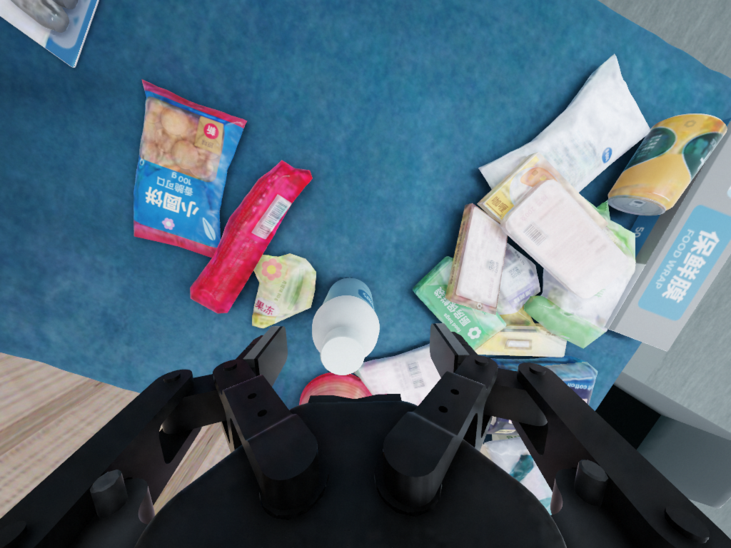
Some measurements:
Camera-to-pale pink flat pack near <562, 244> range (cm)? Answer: 27.7
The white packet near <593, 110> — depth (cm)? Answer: 27.9
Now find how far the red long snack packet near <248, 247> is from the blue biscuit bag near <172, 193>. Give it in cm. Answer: 11.7
